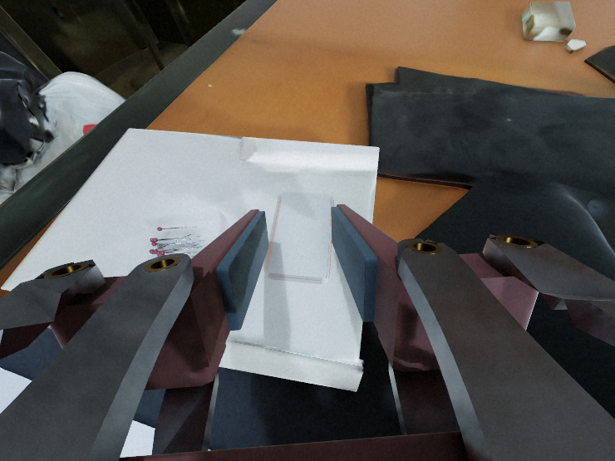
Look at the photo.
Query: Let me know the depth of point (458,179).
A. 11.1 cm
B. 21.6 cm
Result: B
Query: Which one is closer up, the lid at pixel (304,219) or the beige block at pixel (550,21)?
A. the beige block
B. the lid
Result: B
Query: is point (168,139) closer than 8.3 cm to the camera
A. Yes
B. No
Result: B
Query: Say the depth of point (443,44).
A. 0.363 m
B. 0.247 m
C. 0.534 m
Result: A
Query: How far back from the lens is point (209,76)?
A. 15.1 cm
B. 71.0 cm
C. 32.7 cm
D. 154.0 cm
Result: C
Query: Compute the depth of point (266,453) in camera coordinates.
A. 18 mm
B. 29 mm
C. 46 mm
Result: A
